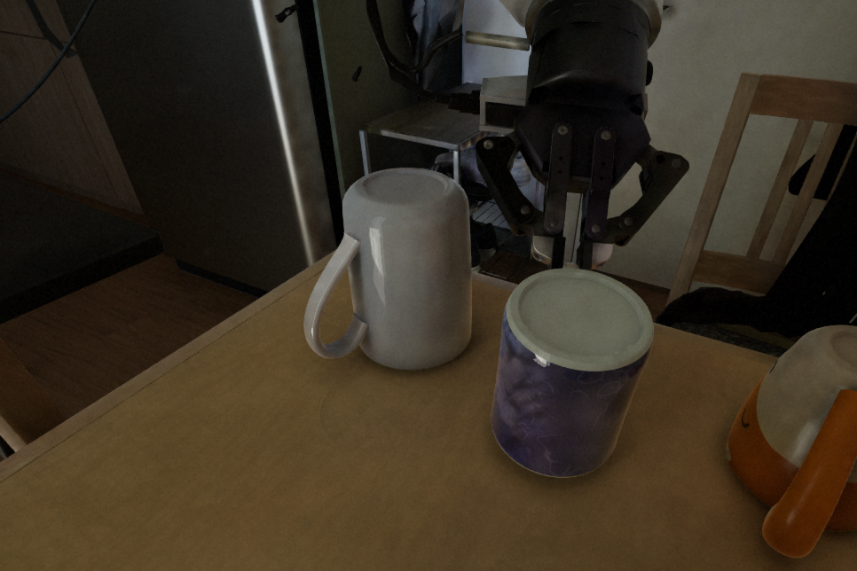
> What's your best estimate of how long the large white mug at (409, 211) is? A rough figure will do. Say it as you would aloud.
six inches
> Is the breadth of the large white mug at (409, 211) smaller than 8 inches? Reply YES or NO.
YES
